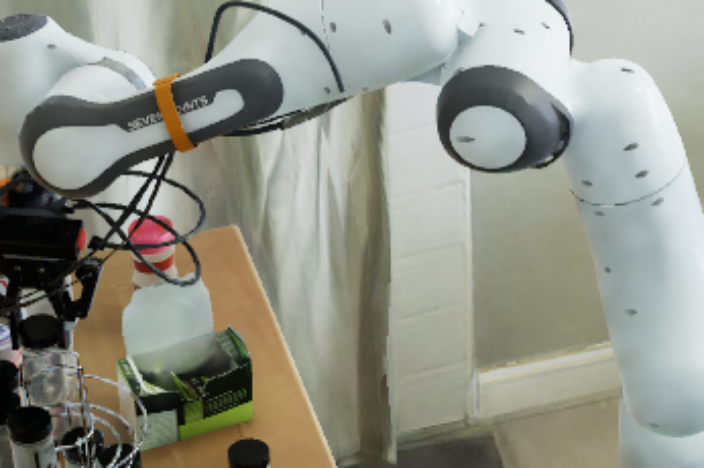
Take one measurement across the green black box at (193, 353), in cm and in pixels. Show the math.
Actual span ≈ 14.5 cm
Edge pixels: (118, 375), (244, 339)
Span in the image = sqrt((244 - 118)^2 + (375 - 339)^2) = 131 px
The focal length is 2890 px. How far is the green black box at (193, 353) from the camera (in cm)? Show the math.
Distance = focal length * actual span / span in the image = 2890 * 14.5 / 131 = 319.9 cm
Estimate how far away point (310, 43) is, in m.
2.622
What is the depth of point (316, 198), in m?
4.060
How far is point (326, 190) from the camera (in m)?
4.060
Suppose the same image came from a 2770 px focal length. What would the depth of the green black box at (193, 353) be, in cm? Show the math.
Distance = focal length * actual span / span in the image = 2770 * 14.5 / 131 = 306.6 cm
